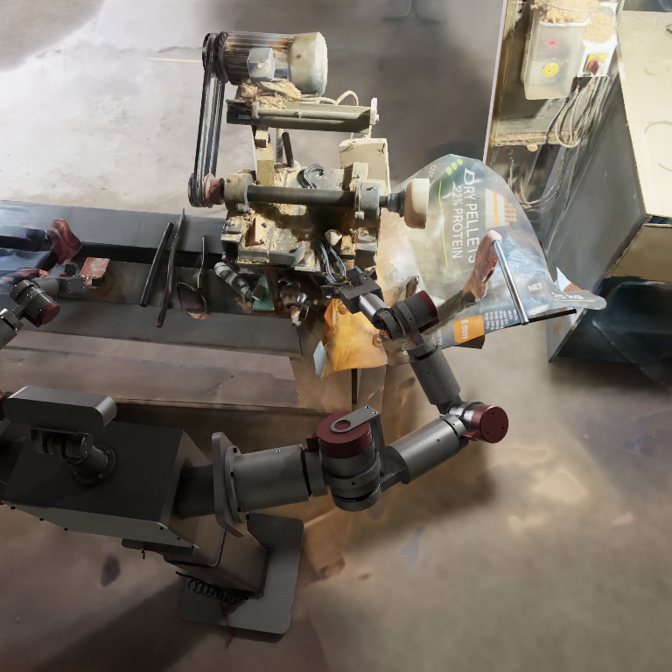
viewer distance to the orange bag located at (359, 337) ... 1.77 m
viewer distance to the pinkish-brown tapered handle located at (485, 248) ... 1.54 m
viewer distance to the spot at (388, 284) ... 1.83 m
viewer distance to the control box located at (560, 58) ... 1.93 m
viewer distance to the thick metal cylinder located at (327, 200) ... 1.57 m
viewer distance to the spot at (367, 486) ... 1.05 m
